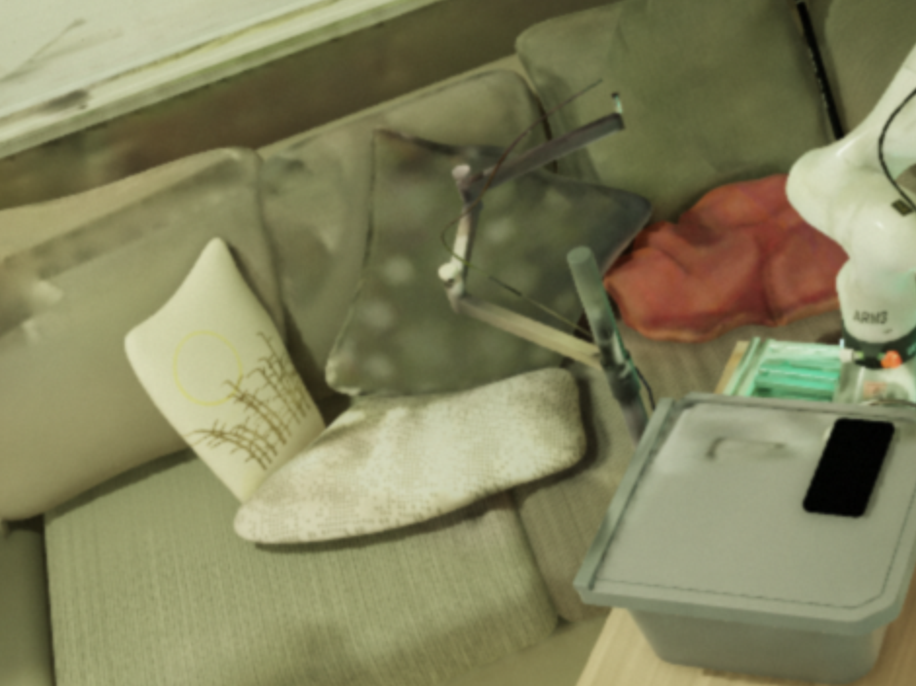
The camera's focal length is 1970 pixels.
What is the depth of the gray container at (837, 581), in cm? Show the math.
Physical size ≈ 36.8 cm
Opposite edges: (741, 673), (777, 397)
Apparent size = √((777 - 741)² + (673 - 397)²) = 278 px
Distance = focal length × physical size / apparent size = 1970 × 36.8 / 278 = 260.8 cm
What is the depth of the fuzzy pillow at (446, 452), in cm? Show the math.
Physical size ≈ 56.7 cm
Opposite edges: (263, 484), (582, 429)
Apparent size = √((582 - 263)² + (484 - 429)²) = 324 px
Distance = focal length × physical size / apparent size = 1970 × 56.7 / 324 = 344.8 cm
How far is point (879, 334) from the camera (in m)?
2.729
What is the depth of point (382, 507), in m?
3.356
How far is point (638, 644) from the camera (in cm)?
264.5
